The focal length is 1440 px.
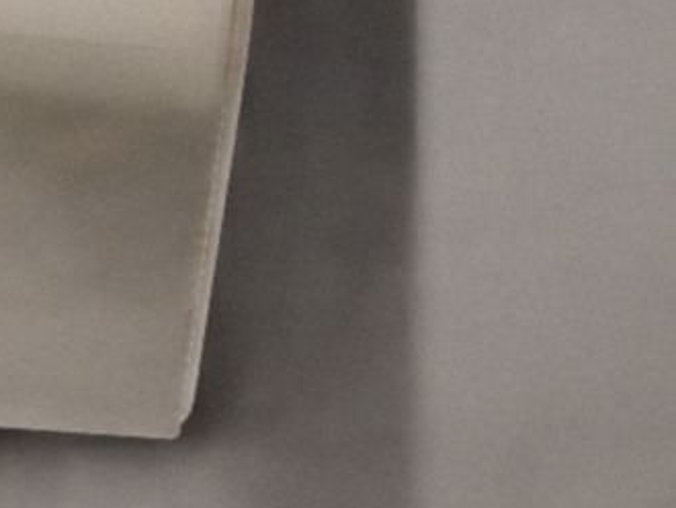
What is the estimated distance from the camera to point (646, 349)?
14.2 cm

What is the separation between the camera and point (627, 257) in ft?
0.479

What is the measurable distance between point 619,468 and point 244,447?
0.035 metres

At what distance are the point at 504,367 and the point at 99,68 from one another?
7.5cm

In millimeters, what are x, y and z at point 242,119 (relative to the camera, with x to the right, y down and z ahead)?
(-10, -14, 147)

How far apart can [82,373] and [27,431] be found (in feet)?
0.081

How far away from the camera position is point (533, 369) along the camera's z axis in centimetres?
13.9

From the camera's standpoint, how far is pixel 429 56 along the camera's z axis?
0.154m

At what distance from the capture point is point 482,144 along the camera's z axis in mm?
150

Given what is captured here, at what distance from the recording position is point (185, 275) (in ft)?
0.300

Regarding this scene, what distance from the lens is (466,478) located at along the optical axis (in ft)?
0.436

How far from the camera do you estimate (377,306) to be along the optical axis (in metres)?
0.139

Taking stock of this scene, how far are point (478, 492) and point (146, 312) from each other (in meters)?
0.048

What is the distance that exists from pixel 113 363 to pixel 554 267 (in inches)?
2.17

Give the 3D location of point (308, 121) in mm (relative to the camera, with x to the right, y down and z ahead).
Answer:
(-3, -14, 148)

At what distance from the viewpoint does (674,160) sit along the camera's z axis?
5.99 inches

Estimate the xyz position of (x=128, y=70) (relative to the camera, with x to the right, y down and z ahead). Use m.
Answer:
(-0.011, -0.009, 0.073)
